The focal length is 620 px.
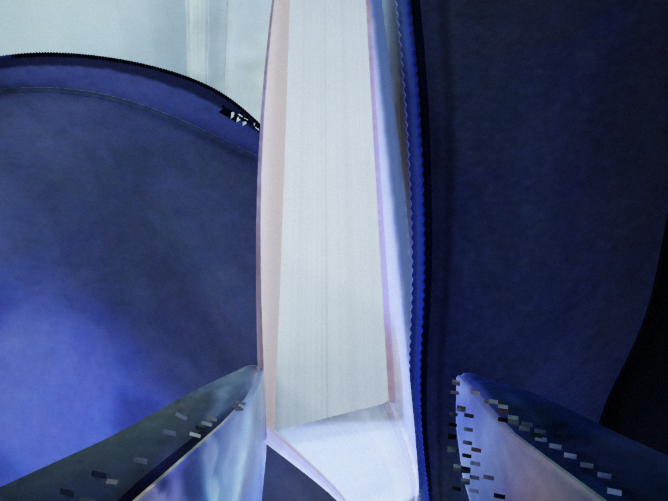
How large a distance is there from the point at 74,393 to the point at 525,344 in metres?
0.191

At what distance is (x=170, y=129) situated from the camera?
380 millimetres

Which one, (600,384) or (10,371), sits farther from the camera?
(10,371)

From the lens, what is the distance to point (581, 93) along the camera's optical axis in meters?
0.106

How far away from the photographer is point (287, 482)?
0.277 meters

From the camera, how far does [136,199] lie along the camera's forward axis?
1.102 ft

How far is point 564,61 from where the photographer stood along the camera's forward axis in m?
0.105

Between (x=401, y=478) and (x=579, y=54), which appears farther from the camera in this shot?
(x=401, y=478)

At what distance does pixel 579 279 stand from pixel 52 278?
0.223 metres

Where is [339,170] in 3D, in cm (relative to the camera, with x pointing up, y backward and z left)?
(1.3, -10.1, -0.1)

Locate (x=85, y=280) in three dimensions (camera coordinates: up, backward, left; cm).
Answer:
(-1.3, -27.2, 10.9)

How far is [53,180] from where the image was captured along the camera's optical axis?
31.7cm

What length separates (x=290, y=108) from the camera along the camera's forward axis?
0.110 meters

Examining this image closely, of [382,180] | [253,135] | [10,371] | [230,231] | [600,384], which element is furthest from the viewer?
[253,135]

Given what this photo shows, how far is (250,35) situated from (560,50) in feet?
1.685

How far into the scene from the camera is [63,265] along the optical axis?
0.272m

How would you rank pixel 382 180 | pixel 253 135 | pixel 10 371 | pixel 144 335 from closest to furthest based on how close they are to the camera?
pixel 382 180, pixel 10 371, pixel 144 335, pixel 253 135

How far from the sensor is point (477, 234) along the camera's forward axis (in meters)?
0.120

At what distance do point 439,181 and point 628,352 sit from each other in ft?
0.160

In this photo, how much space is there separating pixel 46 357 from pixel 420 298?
0.578ft

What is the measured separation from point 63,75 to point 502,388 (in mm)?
356

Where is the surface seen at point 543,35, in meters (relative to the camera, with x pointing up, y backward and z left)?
(0.037, -0.106, -0.036)
